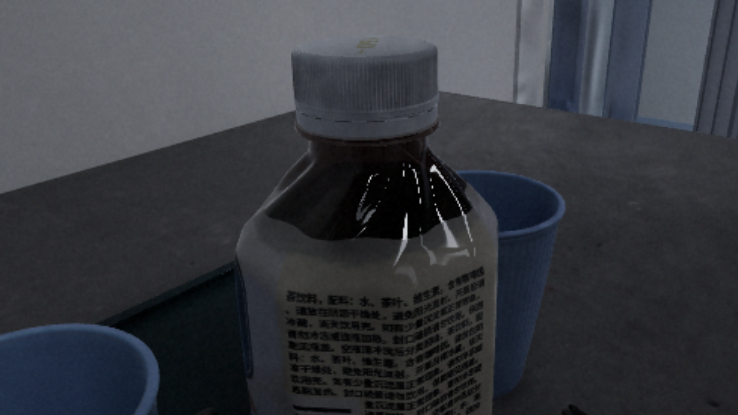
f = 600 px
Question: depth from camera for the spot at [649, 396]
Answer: ~0.317m.

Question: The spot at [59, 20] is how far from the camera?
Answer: ~0.632m.

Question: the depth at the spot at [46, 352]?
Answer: ~0.213m.

